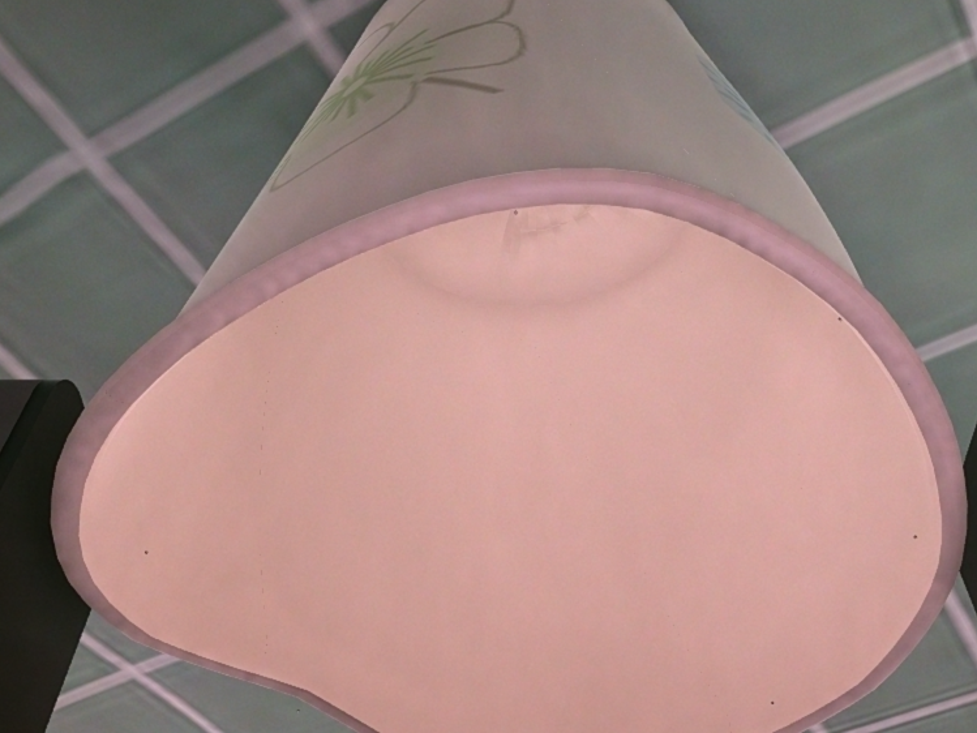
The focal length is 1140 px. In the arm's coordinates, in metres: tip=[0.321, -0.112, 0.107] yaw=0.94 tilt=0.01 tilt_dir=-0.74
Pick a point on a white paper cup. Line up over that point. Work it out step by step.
White paper cup: pixel (598, 484)
Spot straight below the gripper: (530, 148)
Offset right in the picture ≈ 0.009 m
Offset up in the picture ≈ -0.027 m
Picture right, in the arm's axes = (cos(yaw), sin(yaw)) = (cos(0.94), sin(0.94)) = (0.590, 0.808)
Picture up, in the arm's axes = (-sin(yaw), cos(yaw)) = (-0.808, 0.590)
Move = offset right × picture right + offset up × picture up = 0.009 × (0.590, 0.808) + (-0.027) × (-0.808, 0.590) = (0.027, -0.009) m
New position = tip + move = (0.321, -0.112) + (0.027, -0.009) = (0.348, -0.121) m
Distance to move = √(0.027² + (-0.009)²) = 0.028 m
Lined up already (within 0.02 m)? 0.028 ≥ 0.02, so no
